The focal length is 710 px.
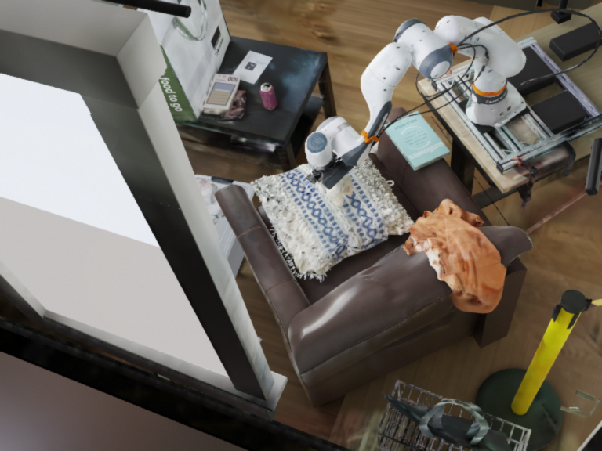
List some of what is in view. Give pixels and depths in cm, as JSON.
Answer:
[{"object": "pink soda can", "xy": [270, 99], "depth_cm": 320.4}, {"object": "wire basket", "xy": [379, 428], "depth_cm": 248.9}, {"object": "barrier post", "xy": [509, 402], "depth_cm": 286.0}, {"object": "orange blanket", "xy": [455, 262], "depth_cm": 230.2}, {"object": "white paper card", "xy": [247, 70], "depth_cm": 342.1}, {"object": "dark tote bag", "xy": [438, 427], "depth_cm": 211.4}]

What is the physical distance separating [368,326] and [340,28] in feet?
7.800

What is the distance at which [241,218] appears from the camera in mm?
2715

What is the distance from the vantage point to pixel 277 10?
14.039ft

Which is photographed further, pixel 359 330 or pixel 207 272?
pixel 359 330

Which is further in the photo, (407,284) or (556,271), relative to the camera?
(556,271)

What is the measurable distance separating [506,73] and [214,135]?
65.18 inches

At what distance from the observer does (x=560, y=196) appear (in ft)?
11.088

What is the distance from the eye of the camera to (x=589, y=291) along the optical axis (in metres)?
3.114

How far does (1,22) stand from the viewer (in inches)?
45.23

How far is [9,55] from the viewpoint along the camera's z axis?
1.195 meters

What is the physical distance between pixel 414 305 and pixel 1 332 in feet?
6.942

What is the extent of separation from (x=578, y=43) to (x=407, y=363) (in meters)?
1.455

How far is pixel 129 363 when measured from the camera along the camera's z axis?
10.499 ft

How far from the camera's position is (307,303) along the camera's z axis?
100.00 inches

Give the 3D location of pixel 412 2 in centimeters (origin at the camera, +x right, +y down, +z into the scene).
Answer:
(65.3, -130.3, 417.4)

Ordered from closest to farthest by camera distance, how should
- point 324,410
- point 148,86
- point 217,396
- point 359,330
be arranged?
point 148,86
point 359,330
point 217,396
point 324,410

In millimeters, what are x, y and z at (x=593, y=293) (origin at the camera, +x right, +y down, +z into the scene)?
(1274, 295, 3107)
